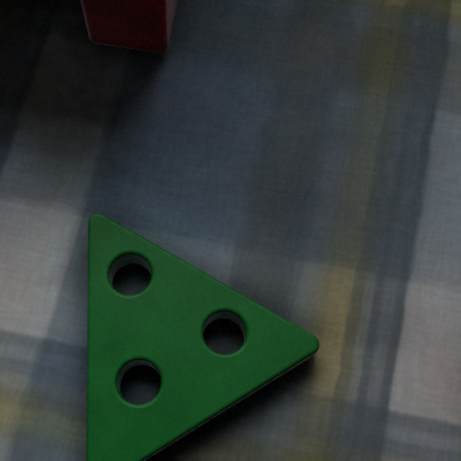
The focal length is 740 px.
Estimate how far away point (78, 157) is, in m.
0.162
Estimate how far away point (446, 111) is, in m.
0.166
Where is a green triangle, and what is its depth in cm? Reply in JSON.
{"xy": [157, 339], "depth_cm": 14.2}
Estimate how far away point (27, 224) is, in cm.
15.7
